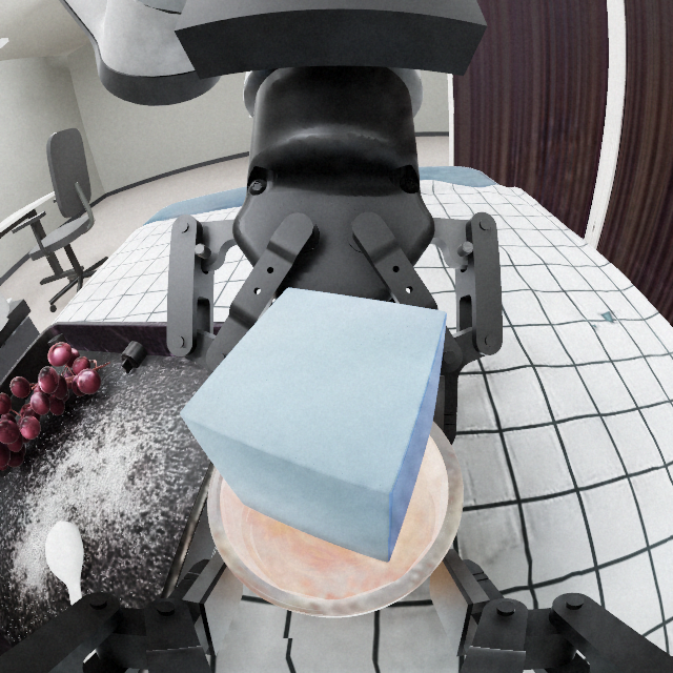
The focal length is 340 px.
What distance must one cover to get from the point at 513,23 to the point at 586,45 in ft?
0.70

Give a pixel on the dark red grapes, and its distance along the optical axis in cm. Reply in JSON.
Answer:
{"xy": [26, 423], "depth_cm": 17.5}

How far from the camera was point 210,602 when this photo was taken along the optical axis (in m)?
0.07

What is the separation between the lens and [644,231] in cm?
45.8

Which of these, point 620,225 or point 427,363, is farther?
point 620,225

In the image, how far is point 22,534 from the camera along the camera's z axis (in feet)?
0.46

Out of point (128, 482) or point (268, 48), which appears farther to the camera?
point (128, 482)

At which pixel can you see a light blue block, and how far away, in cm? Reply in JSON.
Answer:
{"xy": [325, 398], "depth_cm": 6.9}

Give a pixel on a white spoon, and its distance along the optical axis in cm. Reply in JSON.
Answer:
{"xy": [67, 553], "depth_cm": 12.6}

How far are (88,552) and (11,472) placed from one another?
13.2cm

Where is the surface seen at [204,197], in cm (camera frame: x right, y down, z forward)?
(-28.7, -30.3, 66.4)

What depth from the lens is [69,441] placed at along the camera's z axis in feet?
0.67

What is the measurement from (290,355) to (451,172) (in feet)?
2.18

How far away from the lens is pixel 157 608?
0.188ft

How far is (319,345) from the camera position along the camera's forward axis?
0.08m

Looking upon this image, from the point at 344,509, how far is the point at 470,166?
3.719ft

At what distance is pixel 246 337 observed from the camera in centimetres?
8.8

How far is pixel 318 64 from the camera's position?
8.6cm

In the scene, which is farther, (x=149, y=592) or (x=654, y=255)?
(x=654, y=255)

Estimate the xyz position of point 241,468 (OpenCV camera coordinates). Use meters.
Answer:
(-0.023, 0.031, 0.075)
